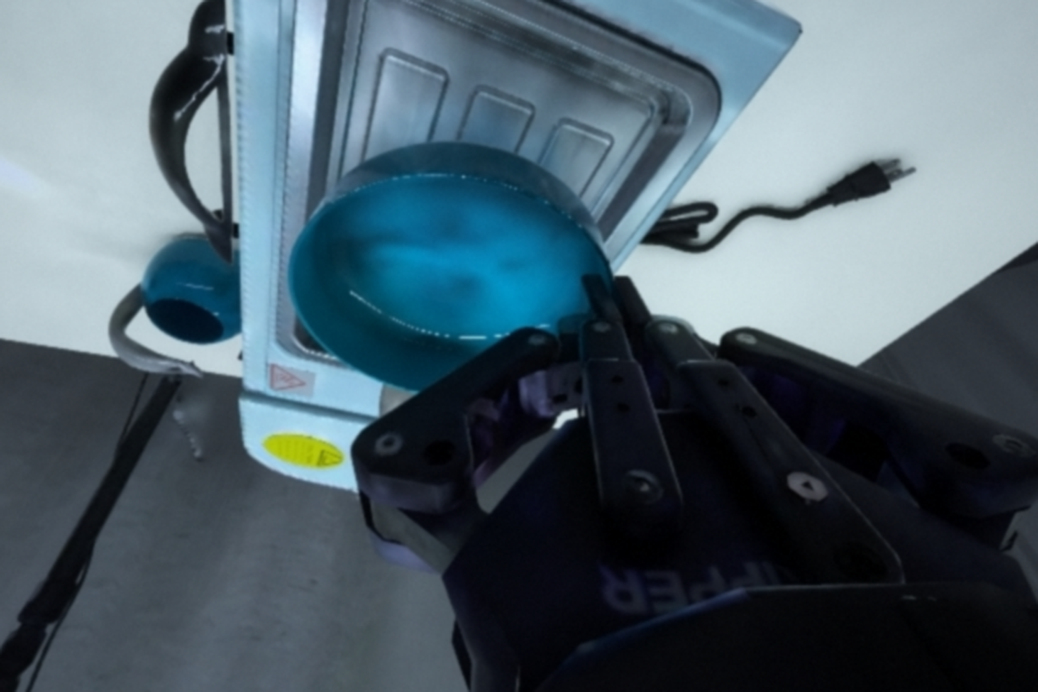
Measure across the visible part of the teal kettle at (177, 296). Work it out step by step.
Physical size ≈ 13.7 cm
Edges: (170, 373), (184, 237)
Size in the image = √((184 - 170)² + (373 - 237)²) = 137 px
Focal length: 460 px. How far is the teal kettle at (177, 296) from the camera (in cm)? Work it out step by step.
Depth = focal length × physical size / size in the image = 460 × 13.7 / 137 = 46.0 cm
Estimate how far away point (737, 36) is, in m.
0.152
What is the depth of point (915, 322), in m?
0.554
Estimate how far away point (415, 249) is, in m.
0.177
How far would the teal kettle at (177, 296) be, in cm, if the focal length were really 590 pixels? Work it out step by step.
Depth = focal length × physical size / size in the image = 590 × 13.7 / 137 = 59.0 cm
